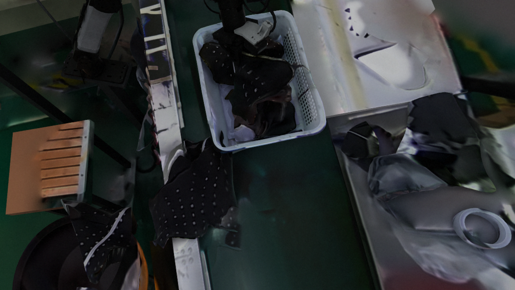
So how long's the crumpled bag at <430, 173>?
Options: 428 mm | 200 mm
200 mm
